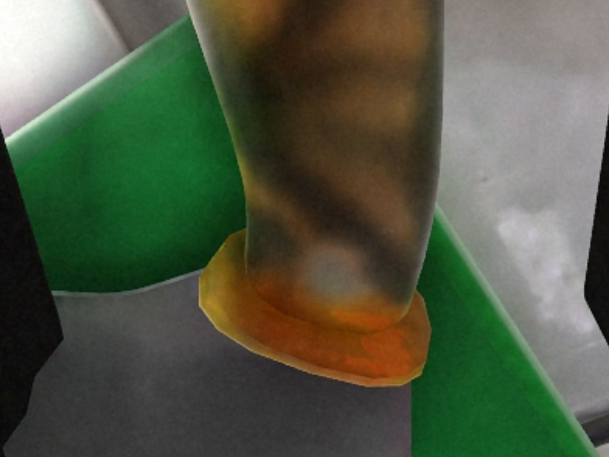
Operator: In three-dimensional space, how far apart are the spot at (505, 375) and the spot at (90, 285)?
Robot: approx 2.3 inches
Operator: the depth at the spot at (389, 325)?
Robot: Roughly 3.4 inches.
Operator: What depth does the camera see the spot at (39, 218) at?
Robot: 3.9 inches or so.
Operator: Give an estimate of the distance between the spot at (159, 370) and the spot at (389, 325).
Robot: Estimated: 1.3 inches.
Operator: How far do you reckon the spot at (39, 218) is from the spot at (227, 383)?
Robot: approx 1.3 inches
